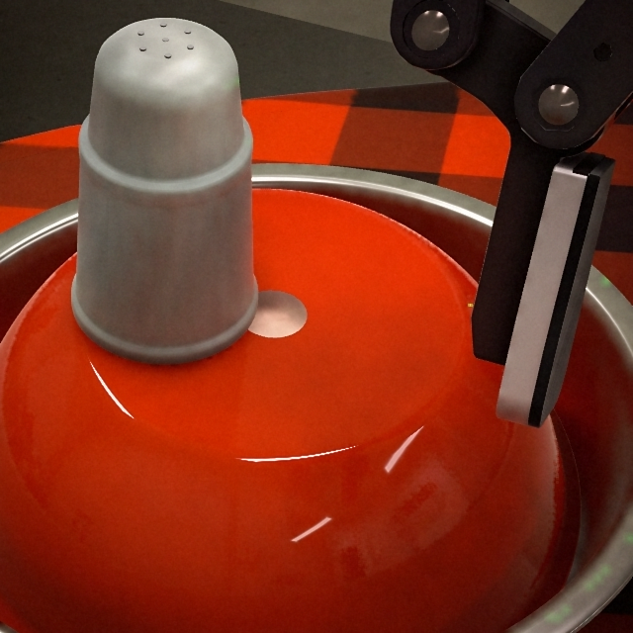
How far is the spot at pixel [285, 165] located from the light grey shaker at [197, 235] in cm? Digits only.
13

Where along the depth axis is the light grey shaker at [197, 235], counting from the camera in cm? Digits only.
36

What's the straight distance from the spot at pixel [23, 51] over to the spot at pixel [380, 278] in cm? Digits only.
180

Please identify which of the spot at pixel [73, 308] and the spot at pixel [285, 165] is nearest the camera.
spot at pixel [73, 308]

